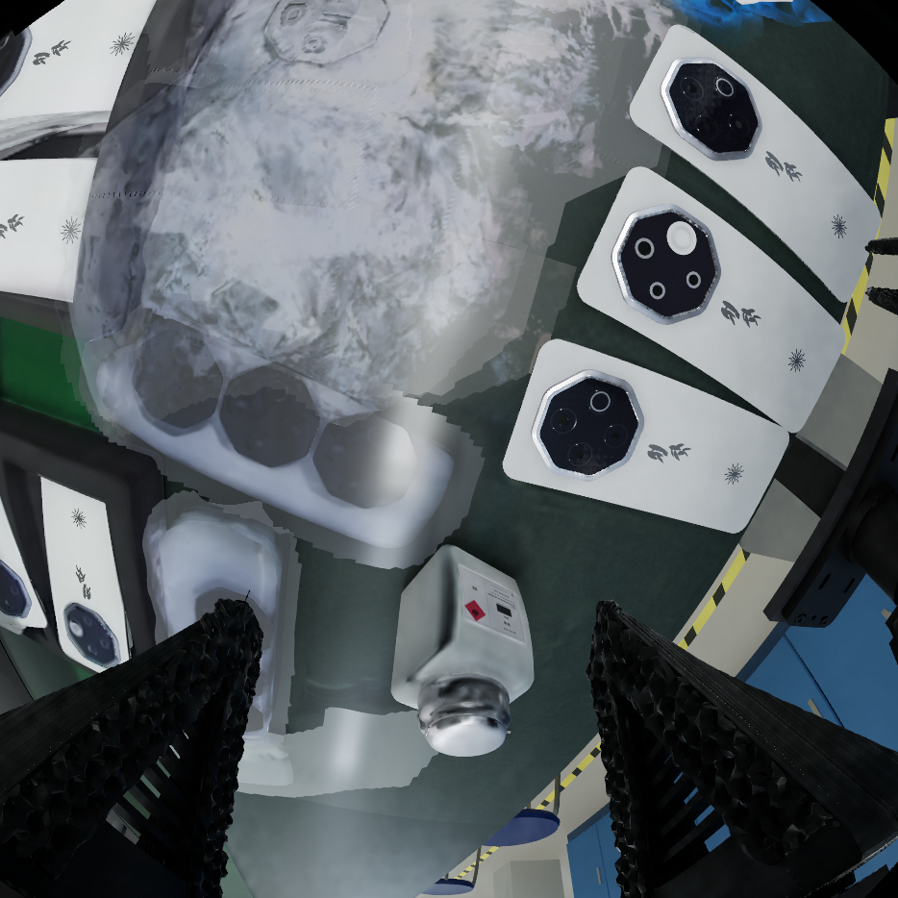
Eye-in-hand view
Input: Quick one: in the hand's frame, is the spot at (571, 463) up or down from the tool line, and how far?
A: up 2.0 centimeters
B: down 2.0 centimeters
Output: B
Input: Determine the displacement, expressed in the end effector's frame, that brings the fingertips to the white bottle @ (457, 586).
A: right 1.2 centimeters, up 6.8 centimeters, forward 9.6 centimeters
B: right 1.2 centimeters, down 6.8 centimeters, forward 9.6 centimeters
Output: B
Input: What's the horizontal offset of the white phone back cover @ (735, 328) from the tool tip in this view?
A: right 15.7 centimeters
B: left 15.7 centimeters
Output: A
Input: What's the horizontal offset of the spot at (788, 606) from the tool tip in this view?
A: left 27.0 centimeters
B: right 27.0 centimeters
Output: B
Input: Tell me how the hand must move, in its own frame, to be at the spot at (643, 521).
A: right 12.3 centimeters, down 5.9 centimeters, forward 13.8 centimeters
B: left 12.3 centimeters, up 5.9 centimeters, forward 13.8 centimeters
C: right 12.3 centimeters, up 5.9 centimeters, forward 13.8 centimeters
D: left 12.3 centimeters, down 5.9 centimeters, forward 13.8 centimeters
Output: A
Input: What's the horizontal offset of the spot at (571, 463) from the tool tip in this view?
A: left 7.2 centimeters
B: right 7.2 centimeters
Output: B
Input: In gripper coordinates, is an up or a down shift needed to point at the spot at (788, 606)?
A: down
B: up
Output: A
